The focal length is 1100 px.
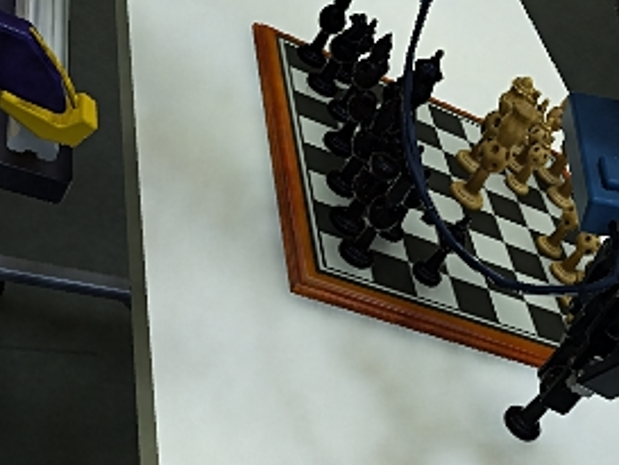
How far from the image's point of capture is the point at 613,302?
681mm

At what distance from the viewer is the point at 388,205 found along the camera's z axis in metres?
0.814

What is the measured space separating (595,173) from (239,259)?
296 mm

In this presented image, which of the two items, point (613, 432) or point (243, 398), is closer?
point (243, 398)

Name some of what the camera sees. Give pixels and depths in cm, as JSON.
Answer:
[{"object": "black rook", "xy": [361, 246], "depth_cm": 83.8}]

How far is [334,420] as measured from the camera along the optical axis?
71.7 cm

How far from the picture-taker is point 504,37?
142.7cm

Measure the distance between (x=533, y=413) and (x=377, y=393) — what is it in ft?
0.364

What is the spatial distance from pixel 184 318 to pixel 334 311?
12.9 centimetres

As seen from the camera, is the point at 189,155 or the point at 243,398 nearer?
the point at 243,398

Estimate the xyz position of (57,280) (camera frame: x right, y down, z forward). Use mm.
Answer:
(-369, 73, 1677)

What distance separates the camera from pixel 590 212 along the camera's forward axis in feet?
1.892

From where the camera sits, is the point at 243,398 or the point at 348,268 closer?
the point at 243,398

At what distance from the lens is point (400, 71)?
3.885 ft

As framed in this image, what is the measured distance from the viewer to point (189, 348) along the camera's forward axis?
705 mm

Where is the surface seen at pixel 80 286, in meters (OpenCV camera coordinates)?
(-0.339, 0.084, 1.689)

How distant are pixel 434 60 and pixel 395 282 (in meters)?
0.194

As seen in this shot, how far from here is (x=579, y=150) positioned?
621 millimetres
